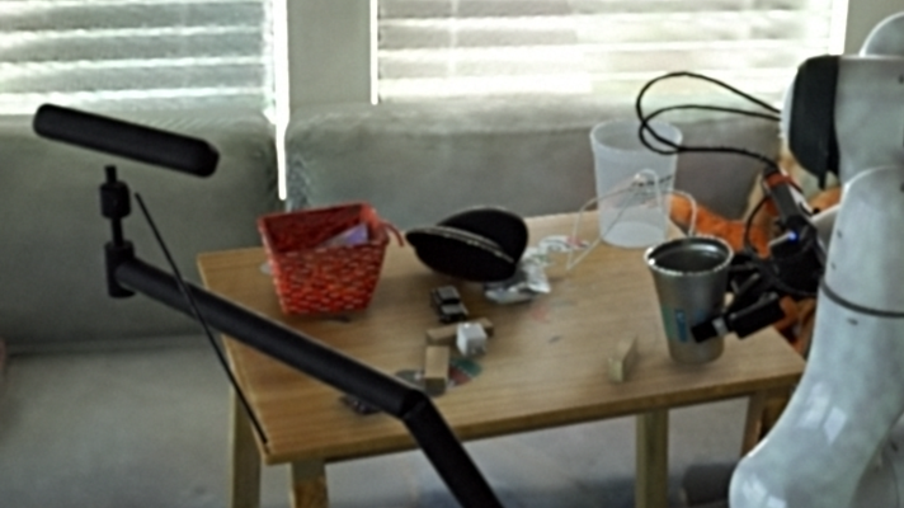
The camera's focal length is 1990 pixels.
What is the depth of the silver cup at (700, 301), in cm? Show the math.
True size ≈ 14.3 cm
Edges: (684, 237), (715, 360)
Apparent size = √((715 - 684)² + (360 - 237)²) = 127 px
Distance = focal length × true size / apparent size = 1990 × 14.3 / 127 = 224.1 cm
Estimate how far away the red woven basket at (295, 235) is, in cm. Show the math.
True size ≈ 13.2 cm
Edges: (271, 268), (385, 252)
Apparent size = √((385 - 271)² + (268 - 252)²) = 115 px
Distance = focal length × true size / apparent size = 1990 × 13.2 / 115 = 228.4 cm
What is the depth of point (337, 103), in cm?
349.3
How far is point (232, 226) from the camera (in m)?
3.24
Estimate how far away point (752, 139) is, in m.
3.43
